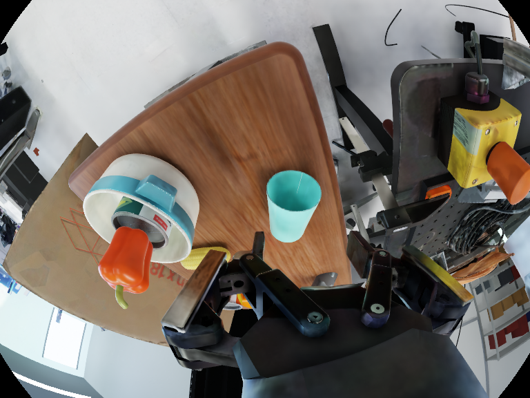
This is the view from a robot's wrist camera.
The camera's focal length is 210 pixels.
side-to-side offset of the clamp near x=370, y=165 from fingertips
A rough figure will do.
Probably 11 centimeters right.
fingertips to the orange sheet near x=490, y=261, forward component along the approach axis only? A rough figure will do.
Still 4 centimeters.
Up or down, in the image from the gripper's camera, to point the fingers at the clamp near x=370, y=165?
Should be up.
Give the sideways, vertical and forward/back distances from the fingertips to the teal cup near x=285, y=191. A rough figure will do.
Shift 2 centimeters left, 3 centimeters up and 6 centimeters forward.
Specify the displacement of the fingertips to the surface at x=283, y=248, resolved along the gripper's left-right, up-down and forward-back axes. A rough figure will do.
Approximately 1 centimeter left, 8 centimeters down and 12 centimeters forward.
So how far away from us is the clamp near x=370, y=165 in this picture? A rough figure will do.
27 centimeters or so.
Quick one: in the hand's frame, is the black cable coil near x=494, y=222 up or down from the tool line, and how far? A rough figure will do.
For the arm to point straight at the black cable coil near x=494, y=222, its up/down shift in the tool frame is 1 centimeter down.
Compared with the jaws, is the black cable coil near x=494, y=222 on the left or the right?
Right, no doubt.
